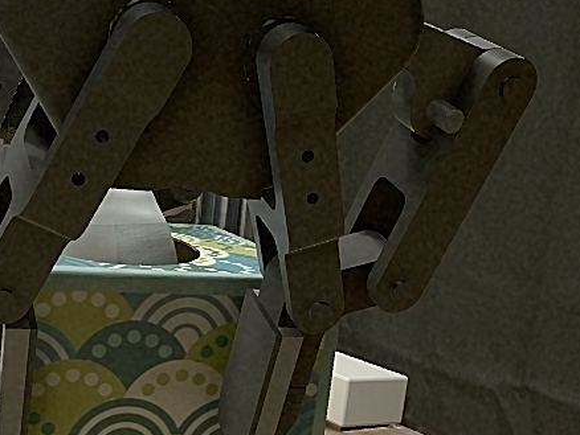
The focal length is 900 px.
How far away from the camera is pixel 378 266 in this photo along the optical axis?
20.2 centimetres

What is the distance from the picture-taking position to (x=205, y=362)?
224 millimetres

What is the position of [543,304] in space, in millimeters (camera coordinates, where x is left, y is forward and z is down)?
(-192, 707, 68)

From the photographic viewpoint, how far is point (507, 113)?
0.193 metres

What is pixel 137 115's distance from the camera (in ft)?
0.523

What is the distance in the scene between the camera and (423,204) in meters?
0.195

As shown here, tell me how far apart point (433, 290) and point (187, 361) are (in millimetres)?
603

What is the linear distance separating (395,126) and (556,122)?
529mm

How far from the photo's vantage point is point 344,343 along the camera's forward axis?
2.981 feet

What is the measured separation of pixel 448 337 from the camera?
2.585ft

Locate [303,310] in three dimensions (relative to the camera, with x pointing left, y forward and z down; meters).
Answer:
(-0.003, 0.196, 0.020)

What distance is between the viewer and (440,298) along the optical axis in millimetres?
798

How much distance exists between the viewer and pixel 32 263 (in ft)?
0.556

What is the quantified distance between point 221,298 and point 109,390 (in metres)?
0.036

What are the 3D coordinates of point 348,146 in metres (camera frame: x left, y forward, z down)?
(-0.056, 0.903, -0.068)

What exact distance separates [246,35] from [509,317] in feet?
1.986

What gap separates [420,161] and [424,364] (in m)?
0.636
